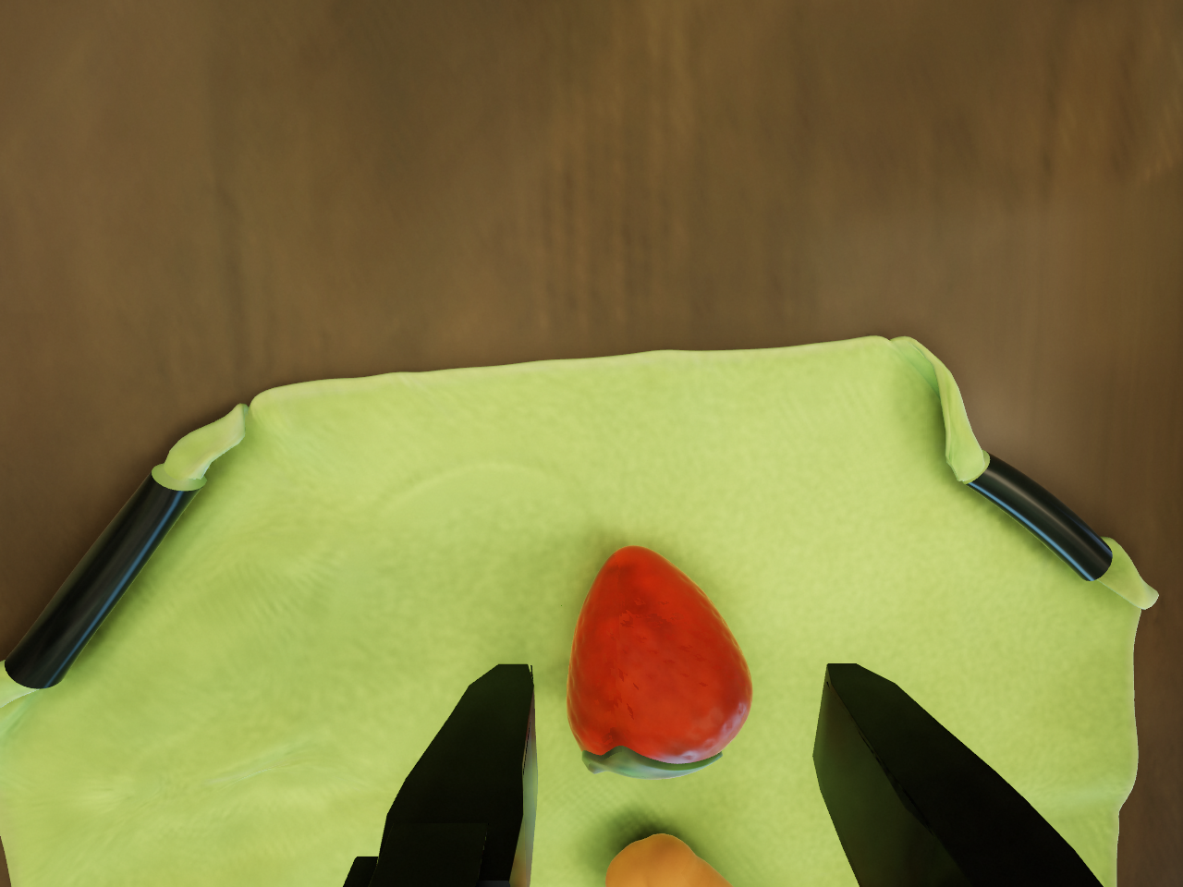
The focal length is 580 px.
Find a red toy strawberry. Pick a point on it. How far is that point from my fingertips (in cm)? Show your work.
Where the fingertips would meet: at (675, 718), depth ≈ 11.2 cm
Red toy strawberry: at (643, 694), depth ≈ 10.8 cm
Forward = object depth - fingertip depth = 10.8 - 11.2 = -0.4 cm
Right of the fingertips ≈ -0.7 cm
Down from the fingertips ≈ -0.7 cm
Distance = sqrt(forward^2 + right^2 + down^2) = sqrt((-0.4)^2 + (-0.7)^2 + (-0.7)^2) = 1.1 cm
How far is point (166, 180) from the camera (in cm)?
11.6
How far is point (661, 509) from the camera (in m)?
0.14
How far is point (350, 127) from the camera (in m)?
0.12
